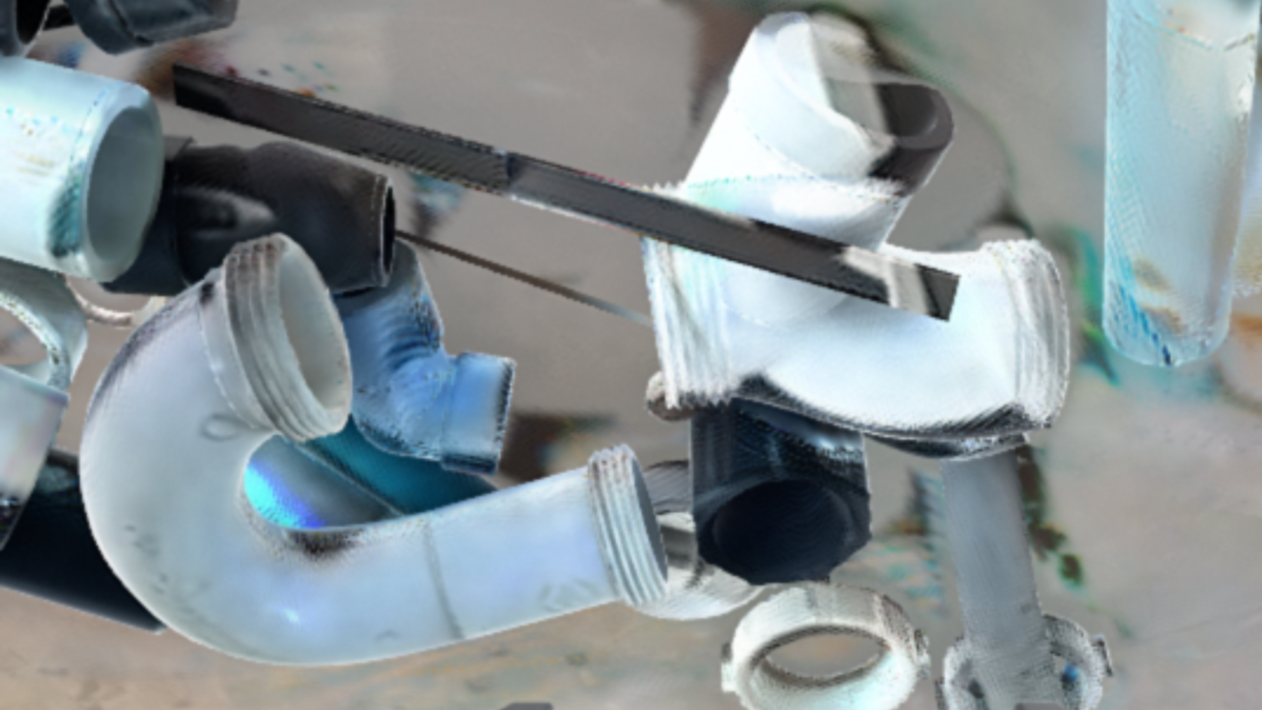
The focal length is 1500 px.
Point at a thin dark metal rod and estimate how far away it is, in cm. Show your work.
Pixel: (511, 179)
Edges: (174, 81), (954, 298)
Apparent span = √((954 − 174)² + (298 − 81)²) = 810 px
Physical span ≈ 16.3 cm
Distance from the camera = focal length × physical span ÷ apparent span = 1500 × 16.3 ÷ 810 = 30.2 cm
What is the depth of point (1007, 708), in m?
0.451
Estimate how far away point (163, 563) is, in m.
0.317
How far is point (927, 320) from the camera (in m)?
0.316
